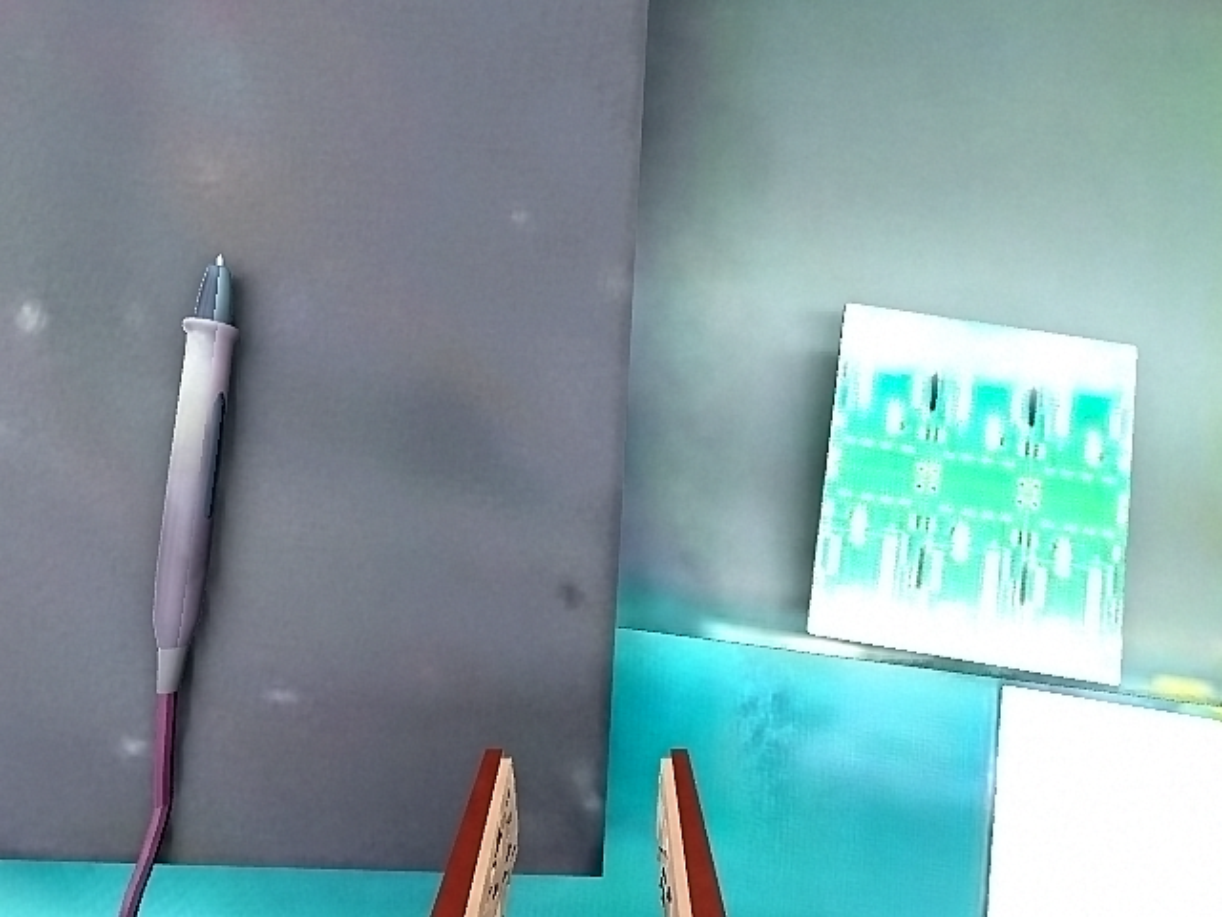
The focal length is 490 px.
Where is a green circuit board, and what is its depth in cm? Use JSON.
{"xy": [1011, 545], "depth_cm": 21.0}
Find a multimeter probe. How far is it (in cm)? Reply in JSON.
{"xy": [170, 629], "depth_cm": 14.1}
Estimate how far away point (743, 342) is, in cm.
25.2
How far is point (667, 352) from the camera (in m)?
0.25
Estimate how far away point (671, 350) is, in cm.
25.2
